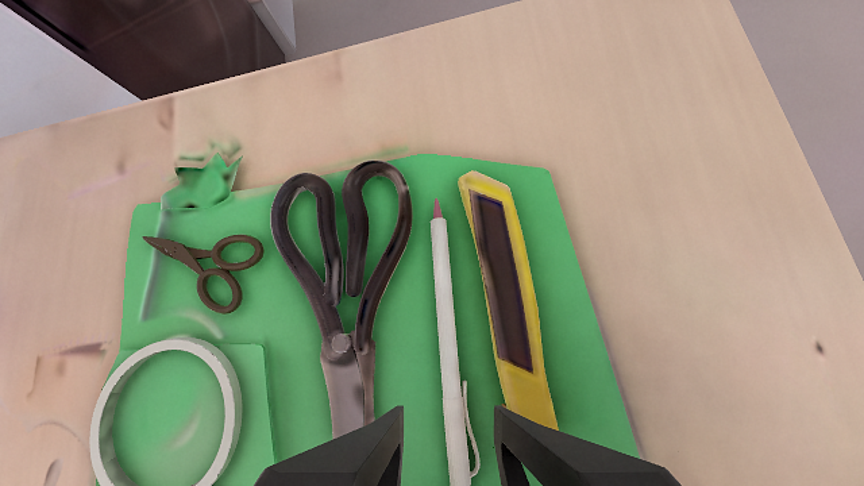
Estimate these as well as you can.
tcp to the small green scrap at pixel 205,185 along the approach axis, how far
Measure in mm.
105
Relative to my gripper, is the yellow utility knife at pixel 508,340 on the left or the right?
right
I need the approach-axis distance from the fingertips to the yellow utility knife at pixel 508,340. Measure in mm.
40
Would moving the gripper 32 mm in its pointing direction leave it still before the large scissors at pixel 350,404? Answer yes or no.
Yes.
What is the Euclidean distance from the gripper fingertips to the spot at pixel 354,385? Measure in mm.
69
